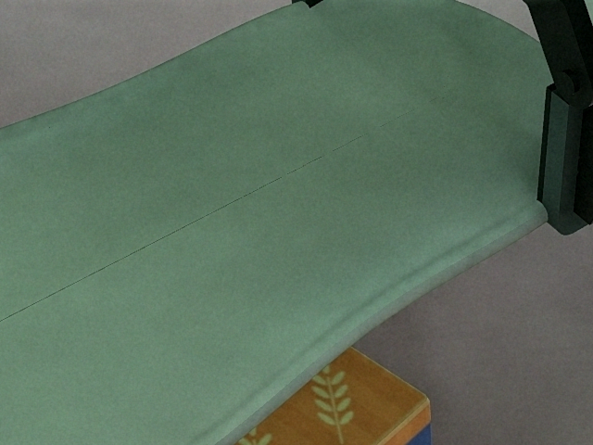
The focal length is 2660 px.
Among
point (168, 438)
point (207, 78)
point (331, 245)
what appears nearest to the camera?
point (168, 438)

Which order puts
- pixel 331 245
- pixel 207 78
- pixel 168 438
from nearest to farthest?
pixel 168 438 → pixel 331 245 → pixel 207 78

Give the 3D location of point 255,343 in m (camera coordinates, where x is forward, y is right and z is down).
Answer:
(0.509, -0.008, 0.023)

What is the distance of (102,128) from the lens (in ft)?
1.811

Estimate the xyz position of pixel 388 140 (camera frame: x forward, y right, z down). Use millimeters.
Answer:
(551, 19, -17)

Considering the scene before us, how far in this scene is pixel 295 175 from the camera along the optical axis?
0.543 metres

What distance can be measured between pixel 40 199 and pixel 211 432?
7.2 cm

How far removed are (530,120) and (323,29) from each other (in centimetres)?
5.1

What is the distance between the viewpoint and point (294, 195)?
0.539 meters

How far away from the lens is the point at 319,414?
55.2 cm

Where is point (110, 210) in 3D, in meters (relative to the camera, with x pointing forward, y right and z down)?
(0.535, -0.037, -0.002)

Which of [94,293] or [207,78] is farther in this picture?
[207,78]

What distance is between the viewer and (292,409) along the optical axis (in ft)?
1.813

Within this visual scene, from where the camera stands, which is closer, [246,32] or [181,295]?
[181,295]

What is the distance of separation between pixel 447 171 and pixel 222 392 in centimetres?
7.6

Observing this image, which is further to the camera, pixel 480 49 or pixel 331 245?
pixel 480 49

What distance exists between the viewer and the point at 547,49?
1.671 feet

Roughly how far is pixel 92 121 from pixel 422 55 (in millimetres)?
73

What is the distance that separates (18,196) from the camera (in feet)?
1.762

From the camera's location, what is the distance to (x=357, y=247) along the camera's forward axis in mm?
528

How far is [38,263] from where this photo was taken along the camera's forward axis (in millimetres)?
524

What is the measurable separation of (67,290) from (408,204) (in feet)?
0.236

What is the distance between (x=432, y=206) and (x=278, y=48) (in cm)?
5.7
